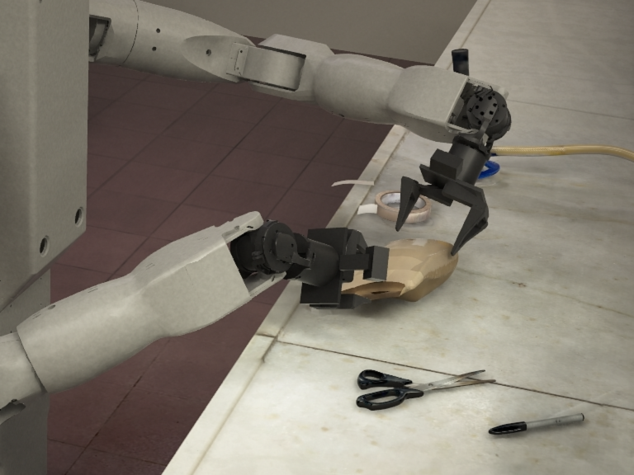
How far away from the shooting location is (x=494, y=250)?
7.334ft

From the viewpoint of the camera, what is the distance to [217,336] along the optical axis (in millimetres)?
3795

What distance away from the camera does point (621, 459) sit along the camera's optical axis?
5.531 feet

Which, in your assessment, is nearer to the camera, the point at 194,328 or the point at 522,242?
the point at 194,328

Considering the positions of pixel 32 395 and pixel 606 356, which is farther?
pixel 606 356

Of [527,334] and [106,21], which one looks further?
[106,21]

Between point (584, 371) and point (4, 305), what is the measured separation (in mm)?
845

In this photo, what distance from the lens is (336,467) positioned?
5.312ft

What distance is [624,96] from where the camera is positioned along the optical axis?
307.6cm

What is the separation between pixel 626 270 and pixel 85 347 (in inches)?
37.58

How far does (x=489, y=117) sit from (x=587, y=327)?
1.122ft

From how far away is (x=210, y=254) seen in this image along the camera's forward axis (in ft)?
5.517

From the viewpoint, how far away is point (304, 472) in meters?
1.604

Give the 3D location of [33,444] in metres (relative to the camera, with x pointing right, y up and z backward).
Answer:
(-0.466, -0.341, -2.260)

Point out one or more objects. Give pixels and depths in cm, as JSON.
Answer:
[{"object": "grey marker", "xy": [537, 423], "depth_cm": 172.8}, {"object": "beige tape roll", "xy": [389, 195], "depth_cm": 237.2}, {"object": "black-handled scissors", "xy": [401, 393], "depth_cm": 176.7}]

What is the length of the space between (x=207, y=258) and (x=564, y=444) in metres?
0.499

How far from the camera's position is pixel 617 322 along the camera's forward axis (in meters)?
2.030

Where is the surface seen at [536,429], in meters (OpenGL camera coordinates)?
(0.277, -0.242, -1.735)
